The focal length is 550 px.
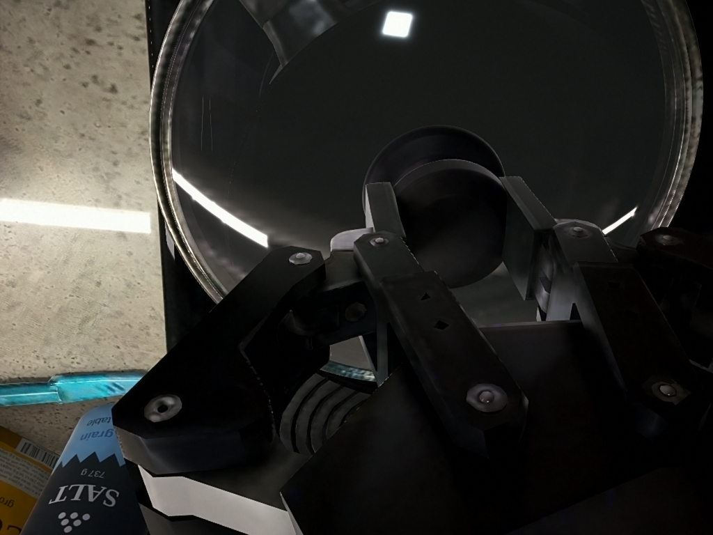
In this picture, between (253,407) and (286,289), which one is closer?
(253,407)

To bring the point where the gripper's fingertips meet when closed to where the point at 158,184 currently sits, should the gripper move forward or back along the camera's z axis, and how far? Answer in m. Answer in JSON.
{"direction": "forward", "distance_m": 0.025}

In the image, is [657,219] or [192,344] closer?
[192,344]

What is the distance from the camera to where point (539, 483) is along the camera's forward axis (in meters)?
0.07

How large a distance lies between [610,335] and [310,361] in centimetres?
6.5

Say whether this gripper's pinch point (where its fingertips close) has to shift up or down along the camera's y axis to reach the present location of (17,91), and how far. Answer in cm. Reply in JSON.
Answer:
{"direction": "up", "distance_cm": 8.9}

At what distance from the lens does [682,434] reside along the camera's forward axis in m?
0.07

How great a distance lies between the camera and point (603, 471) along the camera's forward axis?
74 millimetres

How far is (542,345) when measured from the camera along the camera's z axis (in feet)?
0.32

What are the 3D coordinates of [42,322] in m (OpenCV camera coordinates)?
(-0.242, 0.043, 0.426)

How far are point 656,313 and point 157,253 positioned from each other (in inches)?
14.32

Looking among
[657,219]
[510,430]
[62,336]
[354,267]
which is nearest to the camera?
[510,430]

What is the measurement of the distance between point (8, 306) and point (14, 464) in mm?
143

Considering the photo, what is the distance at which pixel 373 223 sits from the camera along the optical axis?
0.14 m

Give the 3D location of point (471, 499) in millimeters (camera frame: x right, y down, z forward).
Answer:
(15, 30, 72)

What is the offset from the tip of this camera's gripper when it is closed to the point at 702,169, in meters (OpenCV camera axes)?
(0.184, -0.041, 0.162)

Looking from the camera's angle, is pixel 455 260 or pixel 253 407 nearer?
pixel 253 407

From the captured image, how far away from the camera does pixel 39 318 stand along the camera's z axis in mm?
424

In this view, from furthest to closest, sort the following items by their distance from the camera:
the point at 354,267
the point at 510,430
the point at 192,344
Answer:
the point at 354,267 → the point at 192,344 → the point at 510,430

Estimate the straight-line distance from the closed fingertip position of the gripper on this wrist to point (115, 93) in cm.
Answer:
25.9

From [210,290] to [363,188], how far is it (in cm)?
8.0

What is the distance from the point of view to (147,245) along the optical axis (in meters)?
0.40

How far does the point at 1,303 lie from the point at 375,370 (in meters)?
0.40

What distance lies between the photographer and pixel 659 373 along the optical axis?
0.08m

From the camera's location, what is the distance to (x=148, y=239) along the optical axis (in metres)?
0.39

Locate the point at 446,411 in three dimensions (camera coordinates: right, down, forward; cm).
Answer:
(1.3, 2.0, 7.7)
